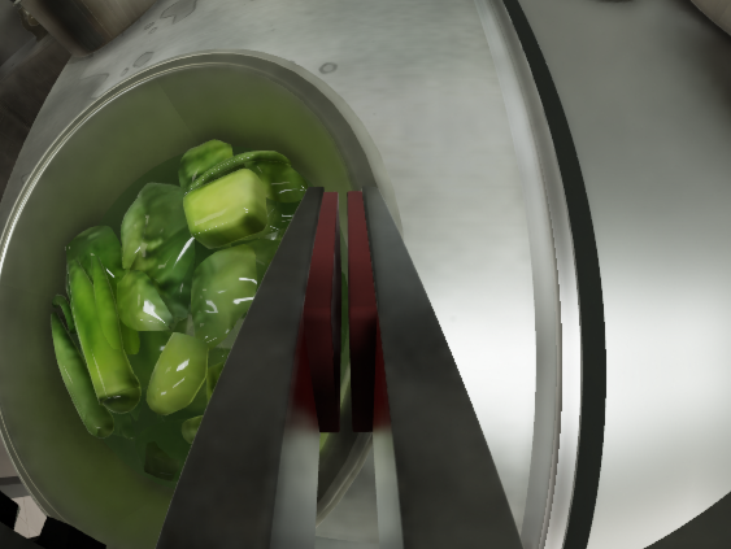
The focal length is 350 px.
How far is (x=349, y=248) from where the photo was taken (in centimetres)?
4.9

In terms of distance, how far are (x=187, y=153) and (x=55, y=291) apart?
9.0 centimetres

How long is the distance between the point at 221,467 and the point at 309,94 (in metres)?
0.085

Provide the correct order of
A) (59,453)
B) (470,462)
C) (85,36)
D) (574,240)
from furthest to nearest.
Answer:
1. (85,36)
2. (574,240)
3. (59,453)
4. (470,462)

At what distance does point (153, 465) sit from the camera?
0.324 ft

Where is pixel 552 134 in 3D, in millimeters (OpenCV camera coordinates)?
(95, -69, 152)

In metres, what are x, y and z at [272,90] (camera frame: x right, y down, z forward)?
(-0.027, -0.053, 0.090)

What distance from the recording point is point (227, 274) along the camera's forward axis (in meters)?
0.107

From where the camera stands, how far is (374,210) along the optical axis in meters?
0.060

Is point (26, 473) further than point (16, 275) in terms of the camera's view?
No

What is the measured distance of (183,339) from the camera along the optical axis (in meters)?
0.097

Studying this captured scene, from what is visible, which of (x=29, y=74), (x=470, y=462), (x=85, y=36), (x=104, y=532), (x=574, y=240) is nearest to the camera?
(x=470, y=462)

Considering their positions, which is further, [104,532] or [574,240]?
[574,240]

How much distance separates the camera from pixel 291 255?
0.046 meters

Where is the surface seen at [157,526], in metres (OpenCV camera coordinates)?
(-0.060, 0.076, 0.073)

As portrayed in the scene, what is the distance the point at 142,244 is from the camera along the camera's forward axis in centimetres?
11.8

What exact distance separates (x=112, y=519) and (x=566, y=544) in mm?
171

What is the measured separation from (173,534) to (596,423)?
154 mm

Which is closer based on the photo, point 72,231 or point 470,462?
point 470,462

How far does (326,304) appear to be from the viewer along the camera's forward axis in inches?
1.50

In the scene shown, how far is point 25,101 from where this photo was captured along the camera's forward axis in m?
0.481

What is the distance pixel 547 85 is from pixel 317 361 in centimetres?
19.7

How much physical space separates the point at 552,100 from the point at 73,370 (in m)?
0.255
